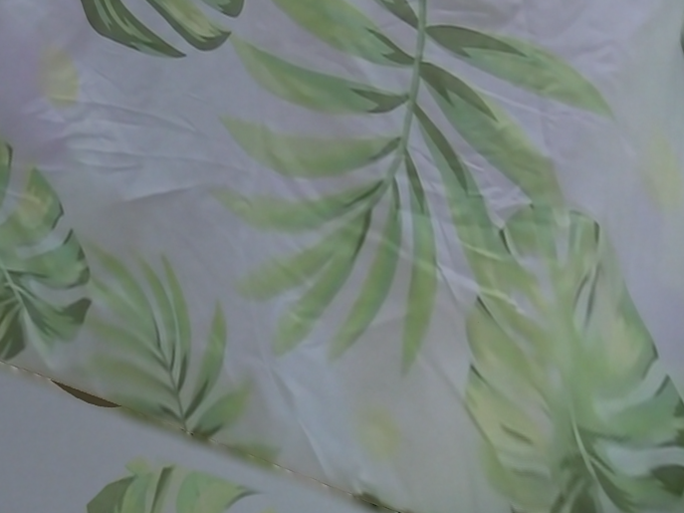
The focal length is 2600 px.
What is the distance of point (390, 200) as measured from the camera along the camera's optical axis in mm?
2042

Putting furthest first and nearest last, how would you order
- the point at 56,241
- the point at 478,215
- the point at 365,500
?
the point at 56,241 > the point at 365,500 > the point at 478,215

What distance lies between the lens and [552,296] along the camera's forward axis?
2.010 m

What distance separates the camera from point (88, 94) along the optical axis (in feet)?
7.241

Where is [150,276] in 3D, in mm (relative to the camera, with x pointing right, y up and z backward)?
(-166, -17, -2251)

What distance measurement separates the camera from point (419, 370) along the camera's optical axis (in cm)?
208.4

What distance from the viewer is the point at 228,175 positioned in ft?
6.970

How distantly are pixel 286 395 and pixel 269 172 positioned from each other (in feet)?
0.680

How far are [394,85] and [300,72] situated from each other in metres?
0.082

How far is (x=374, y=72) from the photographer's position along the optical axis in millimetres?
1993

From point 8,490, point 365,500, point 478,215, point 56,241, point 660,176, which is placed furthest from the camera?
point 8,490

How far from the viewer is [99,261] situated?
2281 mm

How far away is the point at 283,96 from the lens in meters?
2.037

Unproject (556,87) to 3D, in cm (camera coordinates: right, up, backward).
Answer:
(16.0, 12.6, -193.6)

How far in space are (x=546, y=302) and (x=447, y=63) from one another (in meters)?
0.207

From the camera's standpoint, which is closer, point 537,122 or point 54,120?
point 537,122

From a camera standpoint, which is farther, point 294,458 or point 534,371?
point 294,458

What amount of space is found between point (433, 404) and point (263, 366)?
0.170 meters

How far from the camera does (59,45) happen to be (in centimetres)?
220.9

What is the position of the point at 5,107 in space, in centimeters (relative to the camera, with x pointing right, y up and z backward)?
(-29.4, 13.0, -226.8)

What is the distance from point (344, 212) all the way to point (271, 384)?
19.8 centimetres

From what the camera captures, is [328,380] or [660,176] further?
[328,380]

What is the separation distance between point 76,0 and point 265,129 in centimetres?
22.8
